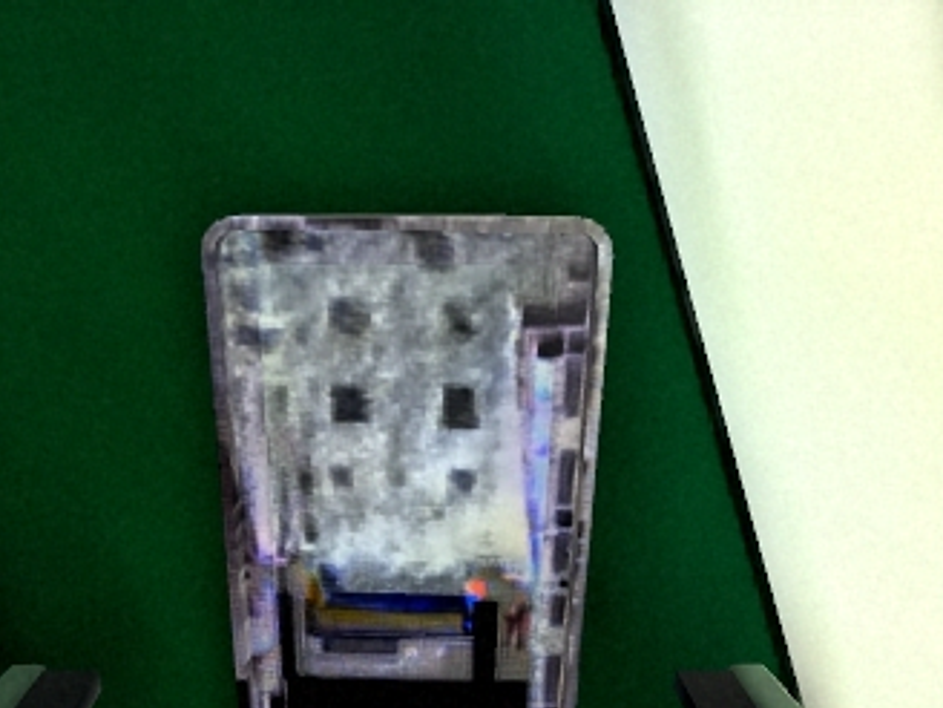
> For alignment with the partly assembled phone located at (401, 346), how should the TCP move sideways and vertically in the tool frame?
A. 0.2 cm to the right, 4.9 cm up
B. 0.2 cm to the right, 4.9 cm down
A.
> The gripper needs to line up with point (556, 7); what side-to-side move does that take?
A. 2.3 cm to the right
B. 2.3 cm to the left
A.
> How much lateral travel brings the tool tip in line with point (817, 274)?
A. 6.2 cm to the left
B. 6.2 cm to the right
B.
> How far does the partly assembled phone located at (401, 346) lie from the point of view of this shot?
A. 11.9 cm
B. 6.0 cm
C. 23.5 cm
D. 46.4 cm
A.
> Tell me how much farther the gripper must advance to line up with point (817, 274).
1.0 cm
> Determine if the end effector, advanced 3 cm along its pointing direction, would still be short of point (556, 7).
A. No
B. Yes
A.
